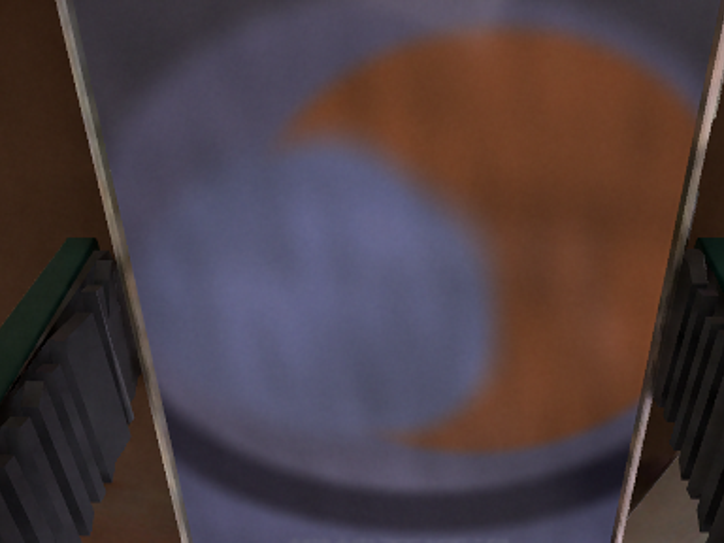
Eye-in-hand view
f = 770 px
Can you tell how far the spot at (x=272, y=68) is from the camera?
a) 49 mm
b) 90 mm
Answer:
b)
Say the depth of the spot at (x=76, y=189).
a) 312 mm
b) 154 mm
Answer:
b)
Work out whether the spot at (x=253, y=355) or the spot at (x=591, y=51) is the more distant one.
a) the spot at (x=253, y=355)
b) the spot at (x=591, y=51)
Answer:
a)
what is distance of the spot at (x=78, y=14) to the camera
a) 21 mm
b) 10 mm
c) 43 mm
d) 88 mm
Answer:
d)
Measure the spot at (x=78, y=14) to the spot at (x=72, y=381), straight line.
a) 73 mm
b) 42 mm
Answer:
b)
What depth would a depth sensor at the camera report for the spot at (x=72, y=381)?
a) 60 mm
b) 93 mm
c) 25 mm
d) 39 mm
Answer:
b)
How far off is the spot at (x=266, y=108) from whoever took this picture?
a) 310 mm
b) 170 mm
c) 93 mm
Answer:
c)
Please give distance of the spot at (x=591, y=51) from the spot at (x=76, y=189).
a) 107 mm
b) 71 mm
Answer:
a)
